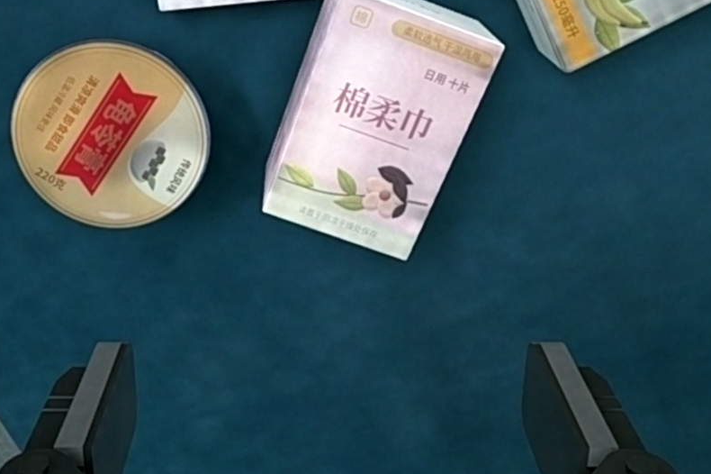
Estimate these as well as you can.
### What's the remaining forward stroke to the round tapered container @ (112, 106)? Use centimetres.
Estimated 15 cm.

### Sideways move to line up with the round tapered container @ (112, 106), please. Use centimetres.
Approximately 8 cm to the left.

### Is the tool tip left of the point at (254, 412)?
no

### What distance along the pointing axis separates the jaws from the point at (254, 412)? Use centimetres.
Around 20 cm to go.

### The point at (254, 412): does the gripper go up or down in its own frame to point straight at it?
Shift down.

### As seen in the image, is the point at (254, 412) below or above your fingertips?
The point at (254, 412) appears below the fingertips in the image.

